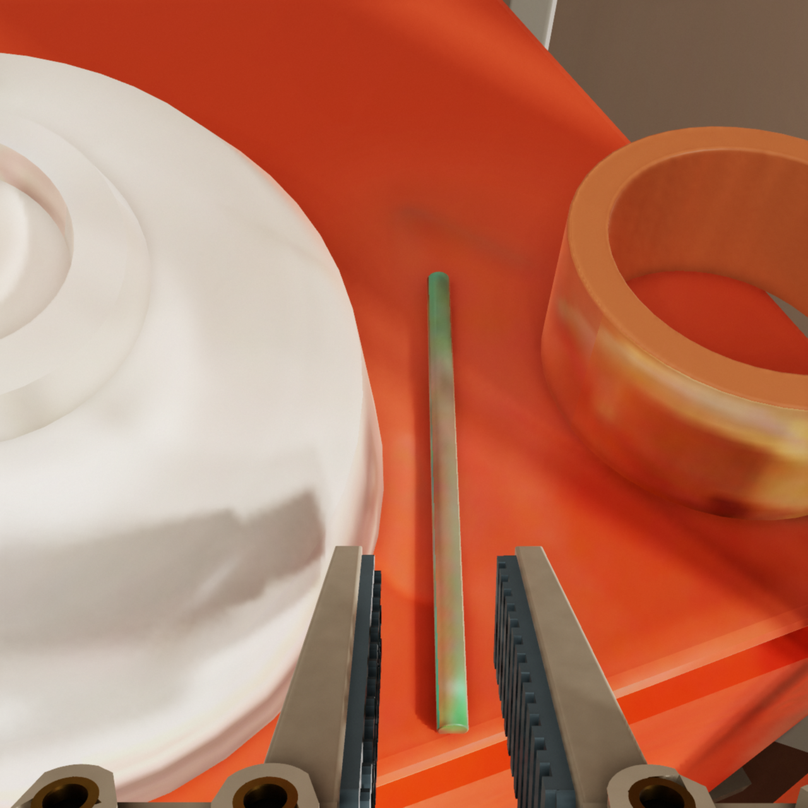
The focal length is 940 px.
Q: Tell me which way, left or right, the TCP should go for the surface at [300, 324].
A) left B) right
A: A
Q: For a straight-on approach to the surface at [459, 648], what lateral and vertical repositioning does the gripper need first?
A) 0.01 m to the right and 0.04 m down B) 0.01 m to the right and 0.04 m up
A: A
Q: What distance along the pointing axis separates the jaws from the thin green stick @ [444, 490]?
A) 0.03 m B) 0.08 m C) 0.05 m
A: B
Q: gap between jaw tips and the surface at [144, 729]?
A) 0.06 m B) 0.09 m C) 0.03 m D) 0.04 m
A: A
Q: How far ahead of the fingertips, along the gripper's axis, is the surface at [300, 324]?
A) 0.03 m B) 0.06 m
A: B
